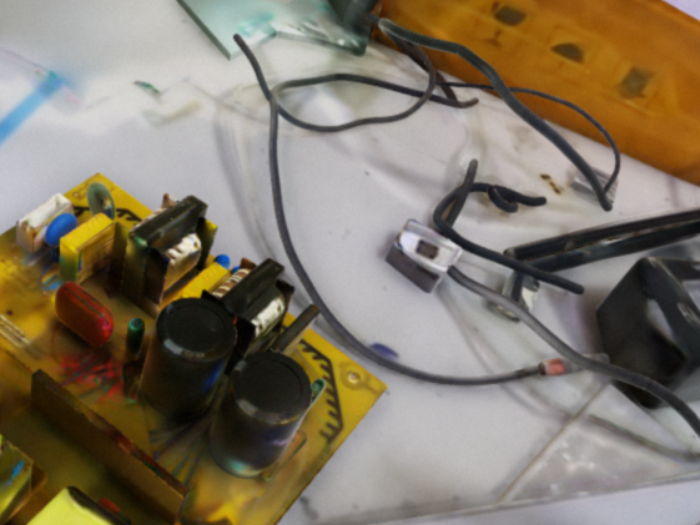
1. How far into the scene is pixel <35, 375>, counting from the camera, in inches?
roughly 8.7 in
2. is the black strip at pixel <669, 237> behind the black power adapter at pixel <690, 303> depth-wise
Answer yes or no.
yes
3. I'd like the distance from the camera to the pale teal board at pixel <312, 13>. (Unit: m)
roughly 0.389 m
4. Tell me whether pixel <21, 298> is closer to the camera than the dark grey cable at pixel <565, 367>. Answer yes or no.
yes
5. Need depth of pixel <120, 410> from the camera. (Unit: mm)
roughly 238 mm
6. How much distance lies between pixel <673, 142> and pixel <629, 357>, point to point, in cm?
roughly 13.2 cm
